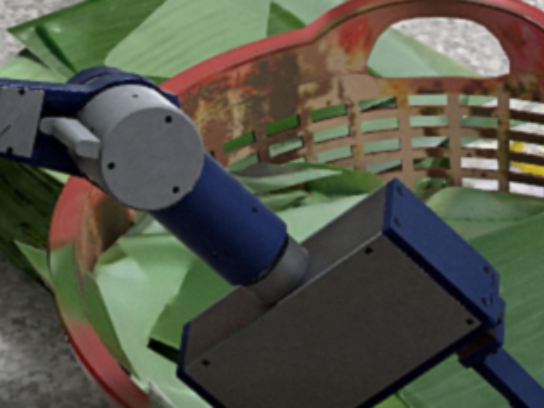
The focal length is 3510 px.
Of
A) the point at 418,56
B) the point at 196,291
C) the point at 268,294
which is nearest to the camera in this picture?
the point at 268,294

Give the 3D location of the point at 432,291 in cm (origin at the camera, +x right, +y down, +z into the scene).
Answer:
(8.2, 4.5, 180.3)

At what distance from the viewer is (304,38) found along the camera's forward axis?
2145 millimetres

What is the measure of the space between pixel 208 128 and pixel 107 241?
12.0 centimetres

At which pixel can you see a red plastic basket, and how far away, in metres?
[284, 87], 2.147 metres

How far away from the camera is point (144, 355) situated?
1958mm

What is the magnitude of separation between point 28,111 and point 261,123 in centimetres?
44.1

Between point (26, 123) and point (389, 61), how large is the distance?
2.176 feet

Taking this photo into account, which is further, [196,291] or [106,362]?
[196,291]

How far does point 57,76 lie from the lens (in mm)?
2307

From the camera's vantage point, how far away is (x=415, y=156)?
219.1 cm

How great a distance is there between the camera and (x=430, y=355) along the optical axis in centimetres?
182.8

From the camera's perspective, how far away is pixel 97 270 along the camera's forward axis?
6.592 feet

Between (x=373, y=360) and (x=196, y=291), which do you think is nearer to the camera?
(x=373, y=360)

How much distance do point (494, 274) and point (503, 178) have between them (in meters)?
0.360

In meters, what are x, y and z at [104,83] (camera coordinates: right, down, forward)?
(-0.082, -0.059, 1.732)

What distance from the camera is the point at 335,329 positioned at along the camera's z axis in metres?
1.823

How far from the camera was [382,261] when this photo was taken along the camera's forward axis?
1794 mm
